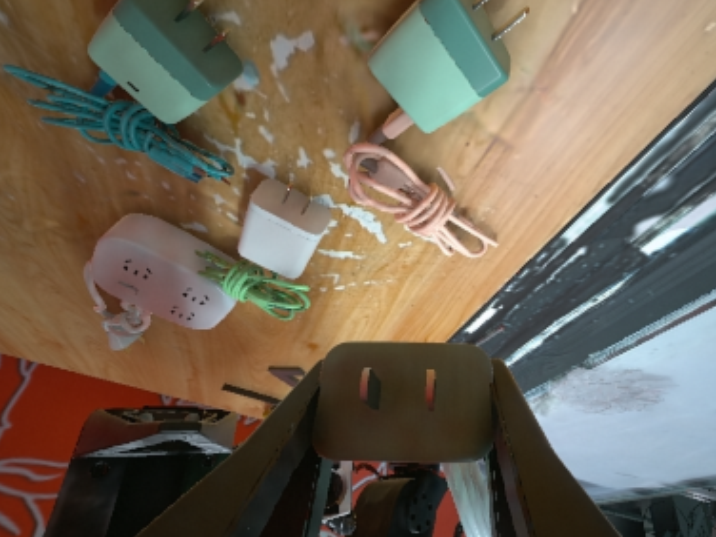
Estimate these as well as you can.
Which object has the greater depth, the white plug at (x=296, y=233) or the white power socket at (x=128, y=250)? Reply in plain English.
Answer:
My answer is the white power socket.
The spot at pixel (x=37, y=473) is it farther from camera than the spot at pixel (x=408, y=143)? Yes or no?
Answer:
yes
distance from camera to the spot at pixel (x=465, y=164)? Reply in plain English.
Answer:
The depth is 19.6 centimeters.
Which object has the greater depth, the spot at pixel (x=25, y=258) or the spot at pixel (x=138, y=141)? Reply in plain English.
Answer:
The spot at pixel (x=25, y=258) sits farther back.
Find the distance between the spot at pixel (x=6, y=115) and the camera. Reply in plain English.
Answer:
28.4 centimeters or so.
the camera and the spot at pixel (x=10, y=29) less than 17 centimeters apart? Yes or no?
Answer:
no
